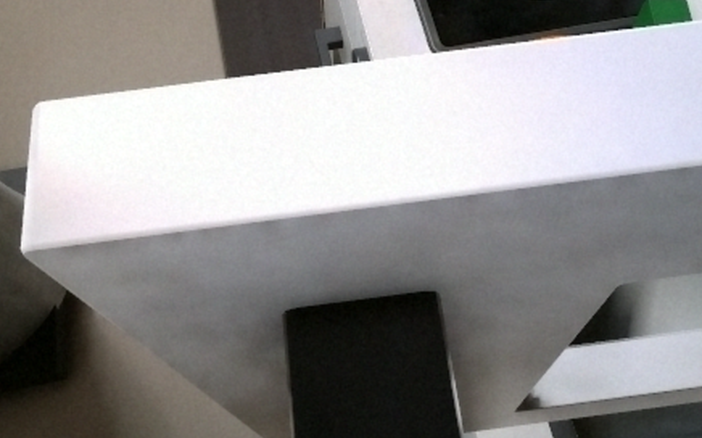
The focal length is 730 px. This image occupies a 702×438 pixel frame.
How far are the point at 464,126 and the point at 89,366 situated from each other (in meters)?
0.540

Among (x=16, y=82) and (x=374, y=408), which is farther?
(x=16, y=82)

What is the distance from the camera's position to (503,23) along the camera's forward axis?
0.518 meters

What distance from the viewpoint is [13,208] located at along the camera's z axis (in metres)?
0.495

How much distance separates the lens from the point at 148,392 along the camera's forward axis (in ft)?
1.729

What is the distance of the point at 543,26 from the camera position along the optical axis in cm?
51.7

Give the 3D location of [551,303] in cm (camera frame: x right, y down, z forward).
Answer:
(1.9, 0.8, 6.8)

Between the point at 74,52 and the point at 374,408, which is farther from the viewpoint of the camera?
the point at 74,52

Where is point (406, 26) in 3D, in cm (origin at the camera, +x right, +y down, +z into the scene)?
(4.0, -14.0, 52.2)

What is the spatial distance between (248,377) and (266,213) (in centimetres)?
4.2

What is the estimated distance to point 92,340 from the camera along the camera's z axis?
54.3 cm

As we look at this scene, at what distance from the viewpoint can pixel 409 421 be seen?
0.056 m

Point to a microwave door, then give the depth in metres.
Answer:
(519, 287), 0.062 metres

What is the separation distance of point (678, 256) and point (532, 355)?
3.3 cm

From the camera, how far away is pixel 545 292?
0.064m

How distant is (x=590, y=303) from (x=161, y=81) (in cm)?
61.8

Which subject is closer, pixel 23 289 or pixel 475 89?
pixel 475 89

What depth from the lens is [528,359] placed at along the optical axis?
91 millimetres
